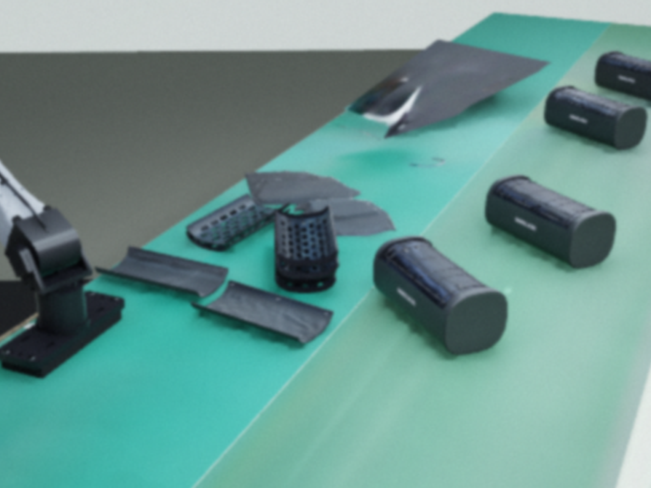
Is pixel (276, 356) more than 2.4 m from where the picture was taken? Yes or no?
No
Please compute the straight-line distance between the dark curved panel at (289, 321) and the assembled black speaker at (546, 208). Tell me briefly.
0.48 m
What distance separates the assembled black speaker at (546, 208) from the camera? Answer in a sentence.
It's 1.62 m away.
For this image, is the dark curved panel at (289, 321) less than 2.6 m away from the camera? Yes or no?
Yes
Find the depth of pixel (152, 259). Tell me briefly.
Somewhere near 1.58 m.
